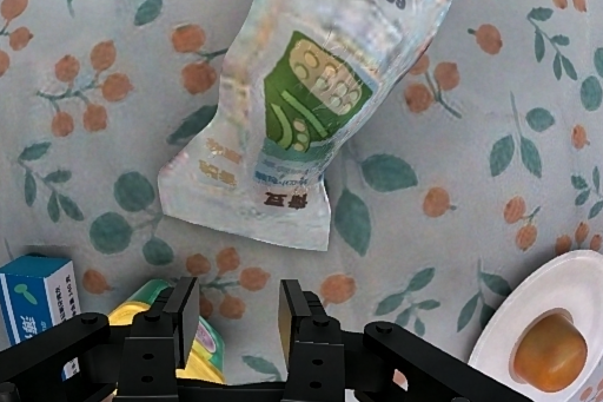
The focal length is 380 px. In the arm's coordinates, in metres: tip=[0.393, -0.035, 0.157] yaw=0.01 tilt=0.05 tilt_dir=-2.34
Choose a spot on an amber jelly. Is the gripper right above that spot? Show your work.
Amber jelly: pixel (537, 362)
Going straight down, the gripper lands at: (248, 233)
Error right in the picture: about 0.257 m
Error up in the picture: about -0.115 m
Picture right, in the arm's axes = (cos(yaw), sin(yaw)) = (cos(0.01), sin(0.01)) = (1.000, 0.010)
Picture up, in the arm's axes = (-sin(yaw), cos(yaw)) = (-0.010, 1.000)
Move = error right * picture right + error up * picture up = 0.257 * (1.000, 0.010) + (-0.115) * (-0.010, 1.000) = (0.258, -0.112) m
Target = tip + move = (0.393, -0.035) + (0.258, -0.112) = (0.651, -0.147) m
Length of the move = sqrt(0.258^2 + (-0.112)^2) = 0.281 m
Lined up (within 0.02 m)? 0.281 >= 0.02, so no
